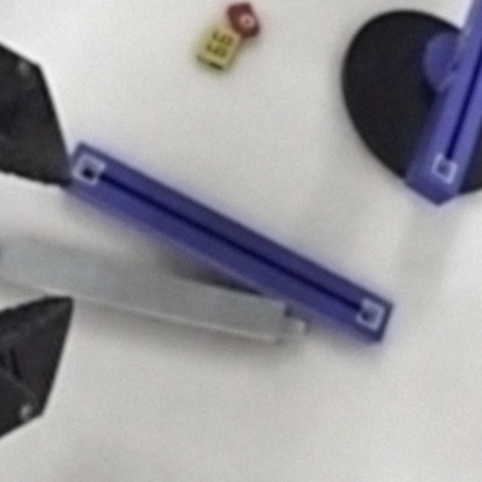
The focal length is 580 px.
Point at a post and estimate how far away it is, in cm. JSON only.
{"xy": [95, 281], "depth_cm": 28.7}
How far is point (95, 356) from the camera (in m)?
0.30
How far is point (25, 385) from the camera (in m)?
0.14
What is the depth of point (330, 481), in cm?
32.2
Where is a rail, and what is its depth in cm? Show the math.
Position in the image: (125, 188)
Opposite edges: (215, 269), (239, 222)
Apparent size = √((239 − 215)² + (269 − 222)²) = 53 px
Real size ≈ 3.0 cm
Distance from the camera = focal length × real size ÷ apparent size = 580 × 3.0 ÷ 53 = 32.8 cm
